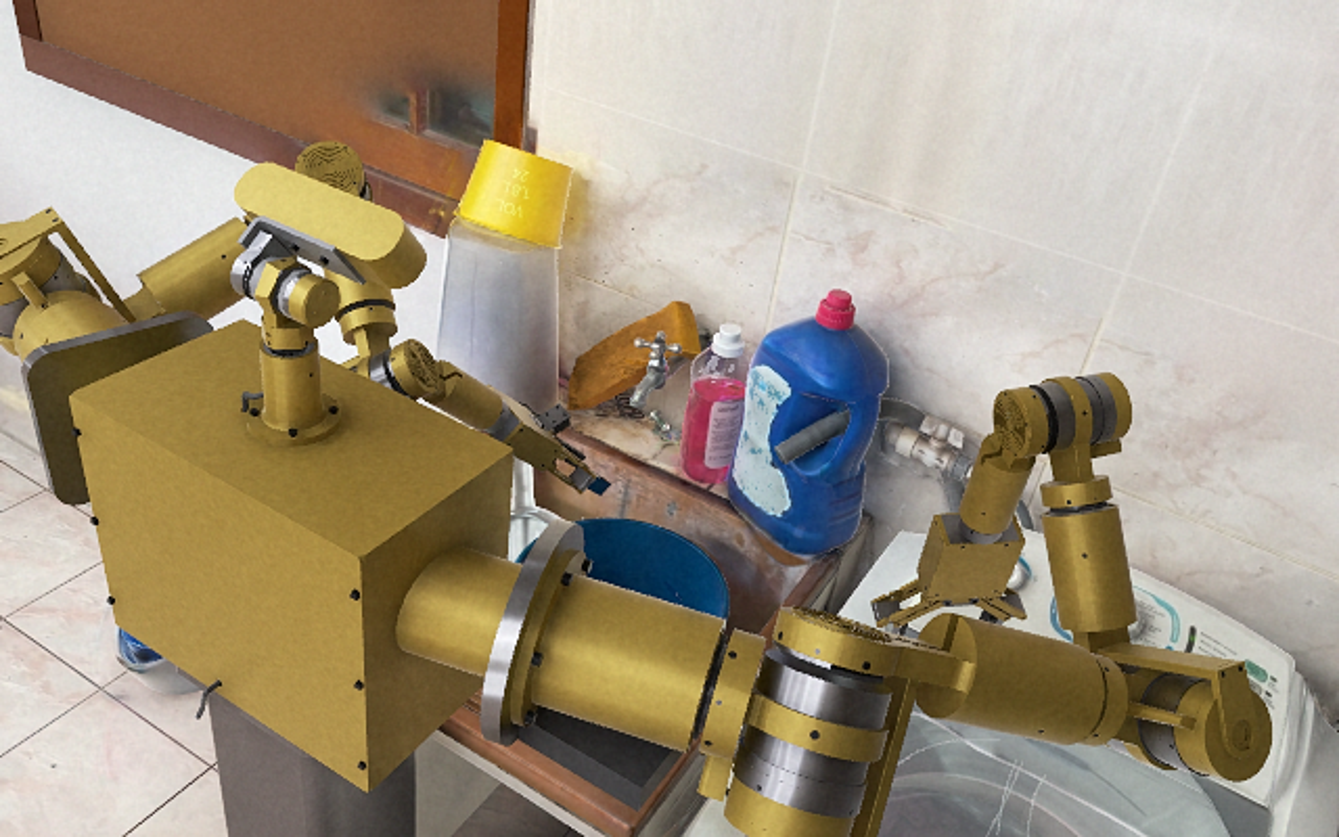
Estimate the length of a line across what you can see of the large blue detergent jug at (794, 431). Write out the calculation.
True size ≈ 17.4 cm
Edges: (743, 421), (867, 447)
Apparent size = √((867 − 743)² + (447 − 421)²) = 127 px
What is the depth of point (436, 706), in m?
0.92
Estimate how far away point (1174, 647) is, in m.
1.32
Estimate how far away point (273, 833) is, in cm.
104.1
